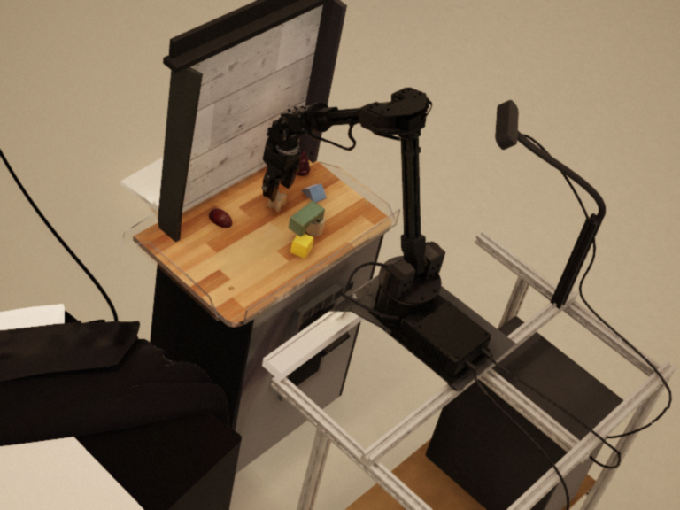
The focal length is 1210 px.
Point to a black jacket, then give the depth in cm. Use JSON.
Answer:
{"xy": [120, 366], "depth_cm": 189.8}

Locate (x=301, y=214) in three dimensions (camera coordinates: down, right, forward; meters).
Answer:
(-0.069, -0.066, 2.079)

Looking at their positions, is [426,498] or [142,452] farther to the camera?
[426,498]

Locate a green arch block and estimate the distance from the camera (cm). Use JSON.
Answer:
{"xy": [306, 217], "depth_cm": 207.7}

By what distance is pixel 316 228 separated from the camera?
2.117 meters

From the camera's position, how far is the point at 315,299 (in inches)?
85.06

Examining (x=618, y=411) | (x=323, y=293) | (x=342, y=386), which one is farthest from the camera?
(x=342, y=386)

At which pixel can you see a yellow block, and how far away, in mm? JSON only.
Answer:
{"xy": [303, 248], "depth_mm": 2074}

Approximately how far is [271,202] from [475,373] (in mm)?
501

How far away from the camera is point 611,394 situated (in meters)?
2.077

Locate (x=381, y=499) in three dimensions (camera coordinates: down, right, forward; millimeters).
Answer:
(448, 75, 2214)

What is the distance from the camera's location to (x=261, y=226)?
6.981ft

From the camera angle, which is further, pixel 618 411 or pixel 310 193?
pixel 310 193

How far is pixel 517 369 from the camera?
6.831 feet

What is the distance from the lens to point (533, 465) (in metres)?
2.071

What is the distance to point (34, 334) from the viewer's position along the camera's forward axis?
1.903m

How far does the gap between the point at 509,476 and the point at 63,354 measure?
80.8 cm

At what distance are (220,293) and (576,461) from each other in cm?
63.5

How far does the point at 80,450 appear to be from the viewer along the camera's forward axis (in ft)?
5.947

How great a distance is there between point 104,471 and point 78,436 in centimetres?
7.5
